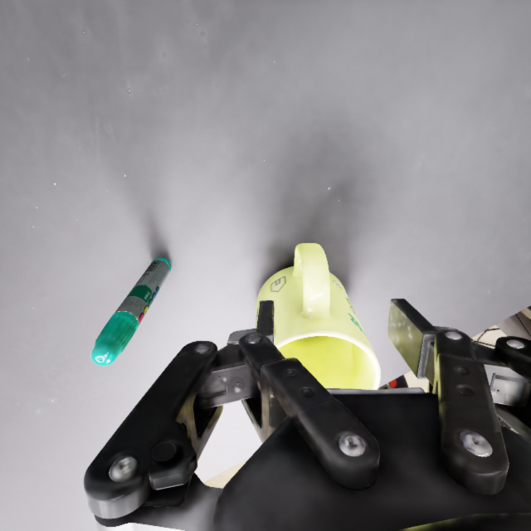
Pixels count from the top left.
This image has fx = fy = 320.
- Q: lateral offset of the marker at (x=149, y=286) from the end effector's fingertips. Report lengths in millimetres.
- Left 120 millimetres
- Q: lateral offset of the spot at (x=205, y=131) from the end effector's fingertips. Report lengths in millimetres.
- Left 79 millimetres
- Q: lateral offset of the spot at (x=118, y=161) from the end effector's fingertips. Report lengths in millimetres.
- Left 147 millimetres
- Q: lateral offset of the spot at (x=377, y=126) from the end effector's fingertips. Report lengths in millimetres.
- Right 46 millimetres
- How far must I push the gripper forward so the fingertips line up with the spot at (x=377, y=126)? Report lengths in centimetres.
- Around 9.8 centimetres
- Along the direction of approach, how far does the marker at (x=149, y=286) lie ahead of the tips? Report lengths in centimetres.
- Around 6.4 centimetres
